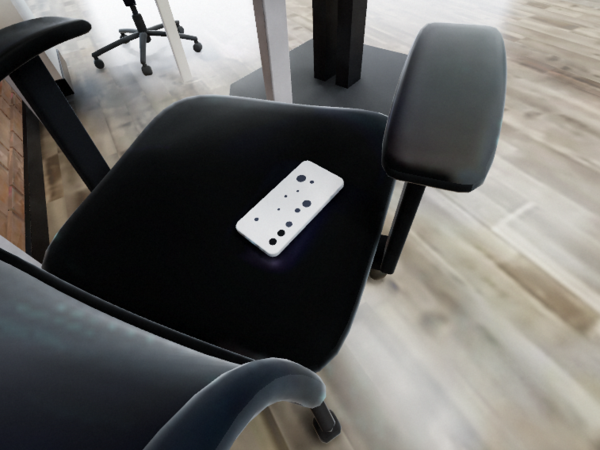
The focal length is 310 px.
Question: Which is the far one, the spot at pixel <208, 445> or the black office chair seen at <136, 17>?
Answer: the black office chair seen at <136, 17>

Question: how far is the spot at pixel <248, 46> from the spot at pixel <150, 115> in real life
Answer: ~83.8cm

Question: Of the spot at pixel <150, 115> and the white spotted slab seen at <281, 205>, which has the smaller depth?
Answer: the white spotted slab seen at <281, 205>

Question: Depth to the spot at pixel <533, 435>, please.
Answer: ~61.8cm

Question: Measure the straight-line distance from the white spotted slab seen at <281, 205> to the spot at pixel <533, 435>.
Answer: ~69.4cm

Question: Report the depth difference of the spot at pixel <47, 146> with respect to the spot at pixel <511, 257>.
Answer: ~49.3cm

